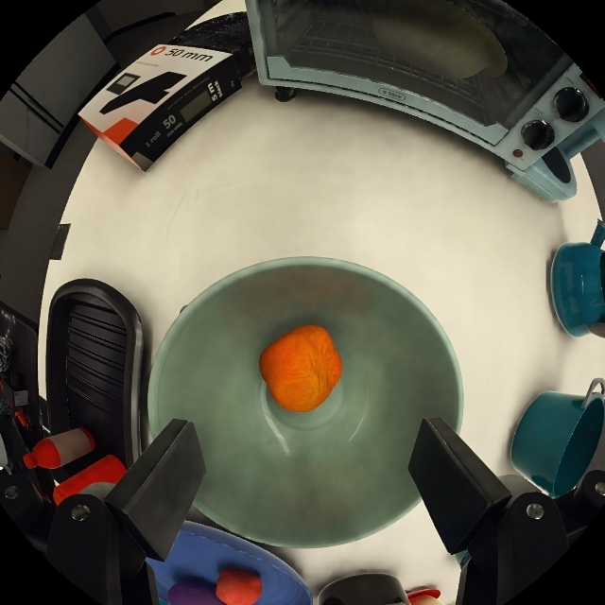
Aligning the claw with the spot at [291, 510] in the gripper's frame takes 0.8 cm to the left and 9.5 cm down.
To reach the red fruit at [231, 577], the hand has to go left.
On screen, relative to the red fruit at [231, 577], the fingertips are higher.
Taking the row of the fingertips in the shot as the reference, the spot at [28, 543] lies below it.
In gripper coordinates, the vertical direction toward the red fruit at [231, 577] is down.
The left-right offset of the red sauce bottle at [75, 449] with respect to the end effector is 23.7 cm to the left.
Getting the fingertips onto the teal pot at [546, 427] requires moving 24.1 cm to the right, 8.5 cm down and 6.1 cm forward.
